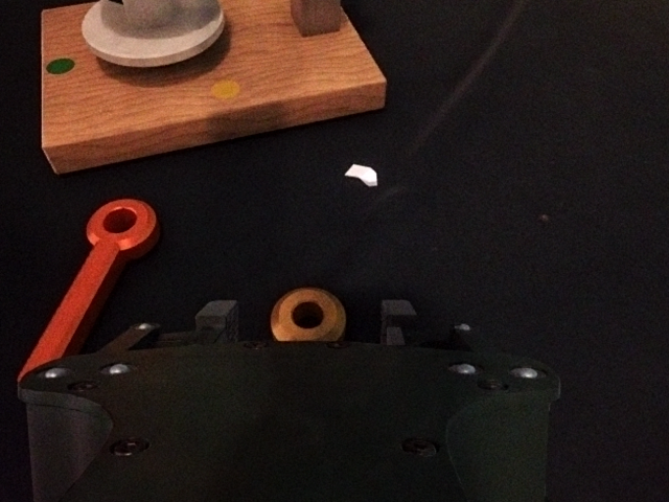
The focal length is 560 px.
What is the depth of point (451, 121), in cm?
25.9
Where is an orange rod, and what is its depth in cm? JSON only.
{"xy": [95, 270], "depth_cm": 20.1}
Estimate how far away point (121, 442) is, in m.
0.071
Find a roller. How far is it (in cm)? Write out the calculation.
Location: (302, 299)
Edge pixels: (271, 314), (344, 314)
Size in pixels = 344 - 271 = 73 px
Real size ≈ 2.5 cm
Distance from the camera = focal length · real size / size in pixels = 560 · 2.5 / 73 = 19.2 cm
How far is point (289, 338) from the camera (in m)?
0.184
